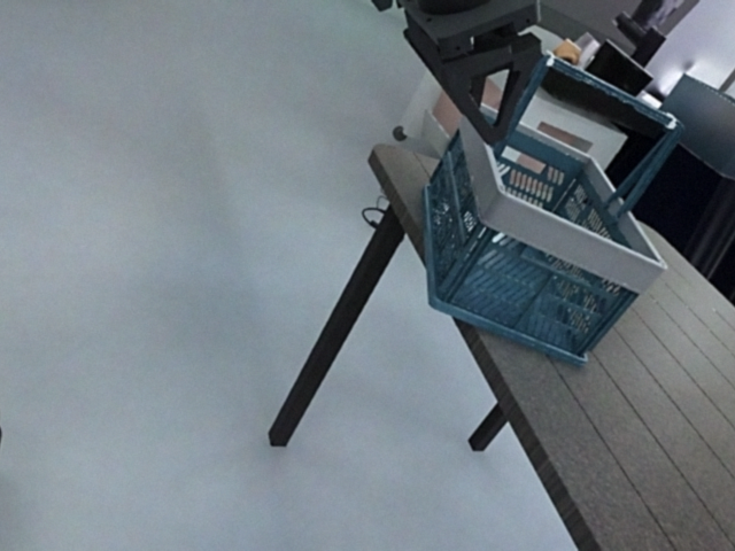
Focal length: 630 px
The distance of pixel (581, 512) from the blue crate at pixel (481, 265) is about 0.250 metres.
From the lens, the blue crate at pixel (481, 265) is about 0.641 metres away.
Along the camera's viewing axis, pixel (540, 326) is 0.730 metres out.
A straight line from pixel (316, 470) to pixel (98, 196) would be 0.962 metres long.
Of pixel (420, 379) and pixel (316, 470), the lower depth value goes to pixel (316, 470).
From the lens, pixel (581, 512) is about 0.515 metres away.
